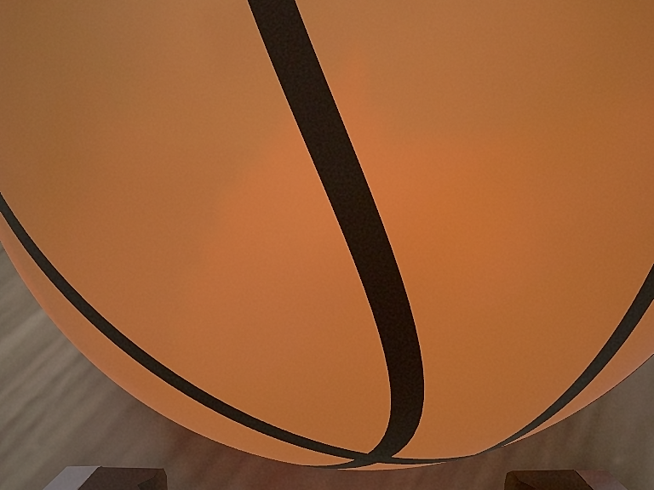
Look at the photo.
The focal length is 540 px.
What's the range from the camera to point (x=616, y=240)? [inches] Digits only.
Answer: 1.8
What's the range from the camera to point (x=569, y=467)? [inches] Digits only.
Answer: 4.6
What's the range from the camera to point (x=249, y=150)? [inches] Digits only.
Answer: 1.6
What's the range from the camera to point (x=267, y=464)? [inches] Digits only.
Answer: 4.7
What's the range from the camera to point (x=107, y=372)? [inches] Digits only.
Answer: 2.6
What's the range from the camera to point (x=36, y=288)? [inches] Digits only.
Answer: 2.5
